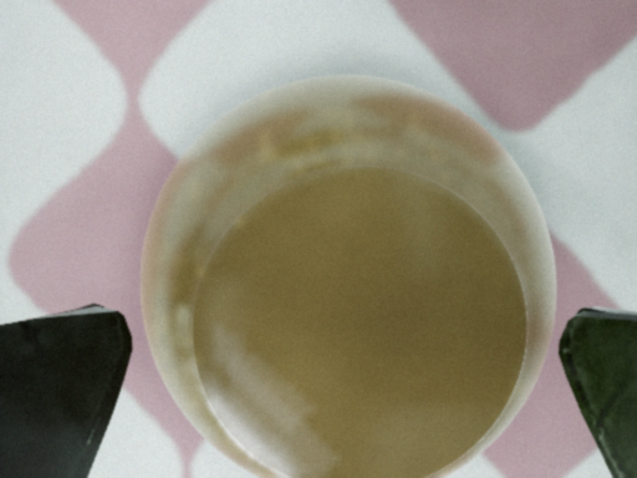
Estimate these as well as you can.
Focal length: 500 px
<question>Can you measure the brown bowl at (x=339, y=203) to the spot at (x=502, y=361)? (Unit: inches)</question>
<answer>1.8</answer>
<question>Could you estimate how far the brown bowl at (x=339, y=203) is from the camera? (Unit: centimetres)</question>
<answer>9.5</answer>
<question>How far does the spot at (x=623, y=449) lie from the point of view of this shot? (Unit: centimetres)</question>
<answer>7.9</answer>
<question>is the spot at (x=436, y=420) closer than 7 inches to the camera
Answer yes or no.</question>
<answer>yes</answer>
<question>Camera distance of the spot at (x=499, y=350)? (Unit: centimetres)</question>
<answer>9.9</answer>
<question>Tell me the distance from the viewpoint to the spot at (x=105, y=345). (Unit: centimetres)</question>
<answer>8.9</answer>
